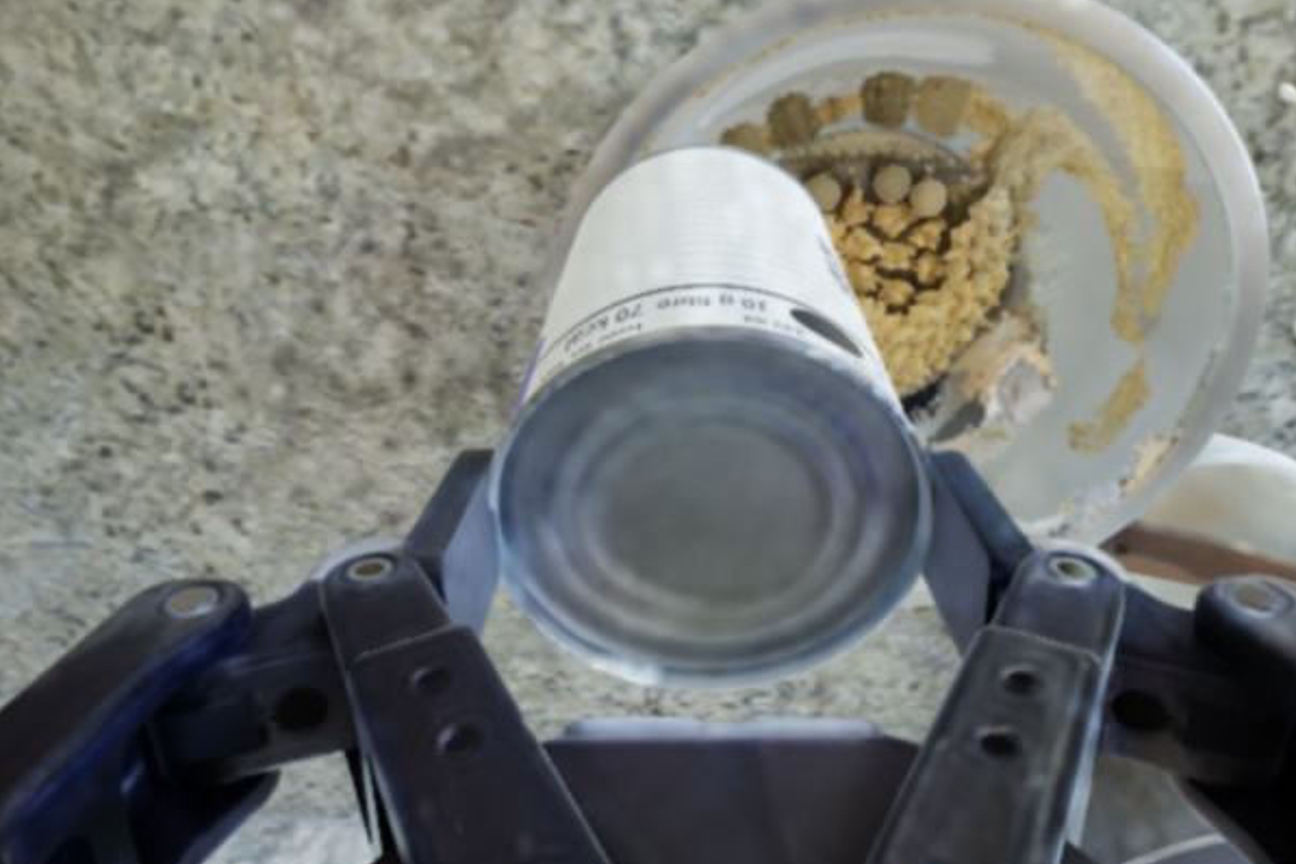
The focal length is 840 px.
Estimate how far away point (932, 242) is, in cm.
34.2
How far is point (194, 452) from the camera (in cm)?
40.8
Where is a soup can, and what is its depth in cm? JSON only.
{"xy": [741, 541], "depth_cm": 14.5}
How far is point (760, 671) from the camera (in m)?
0.157
